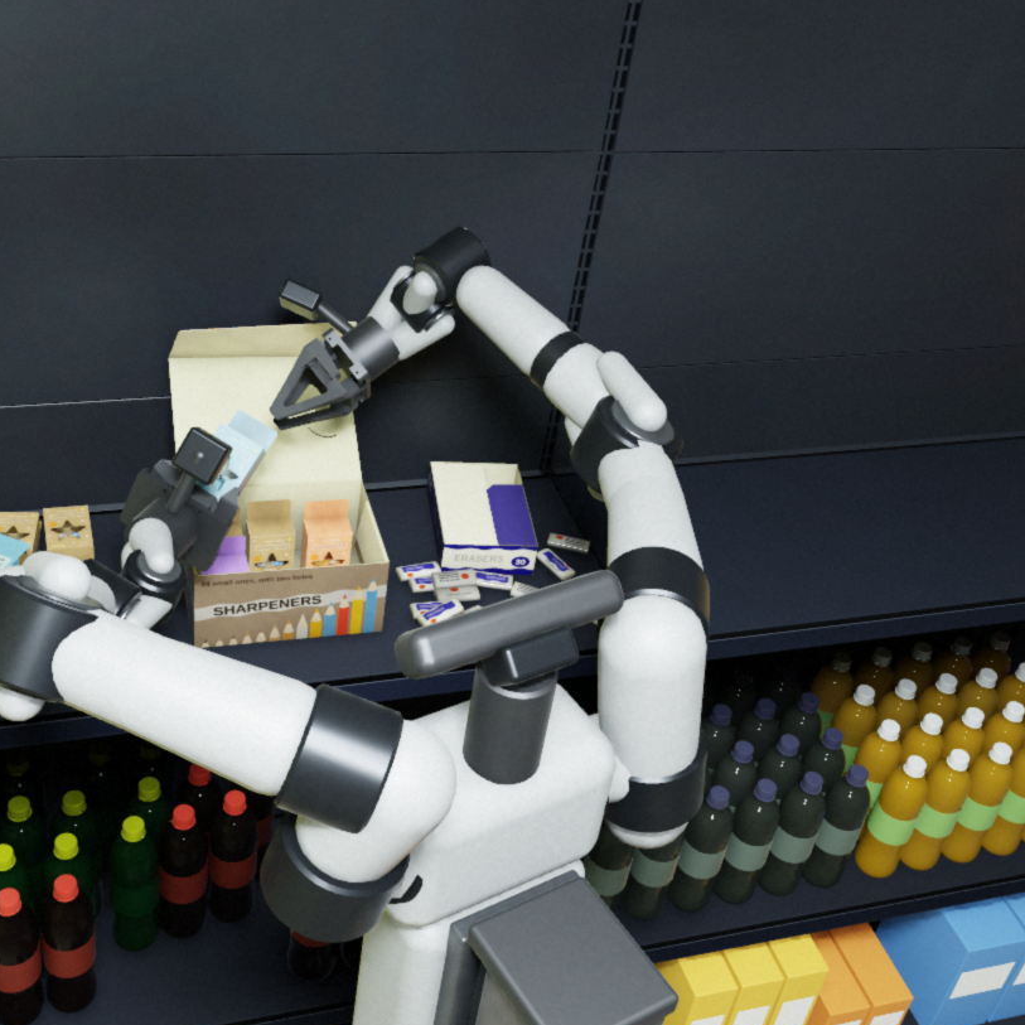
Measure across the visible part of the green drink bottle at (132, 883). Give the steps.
Actual span ≈ 6.3 cm
Edge pixels: (109, 883), (159, 883)
Apparent span = 159 − 109 = 50 px
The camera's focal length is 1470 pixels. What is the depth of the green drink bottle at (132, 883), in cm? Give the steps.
Distance = focal length × actual span ÷ apparent span = 1470 × 6.3 ÷ 50 = 185.2 cm
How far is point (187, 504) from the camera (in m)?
1.411
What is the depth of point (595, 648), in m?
1.660
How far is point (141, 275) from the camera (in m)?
1.600
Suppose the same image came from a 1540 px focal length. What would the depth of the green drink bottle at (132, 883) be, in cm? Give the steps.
Distance = focal length × actual span ÷ apparent span = 1540 × 6.3 ÷ 50 = 194.0 cm
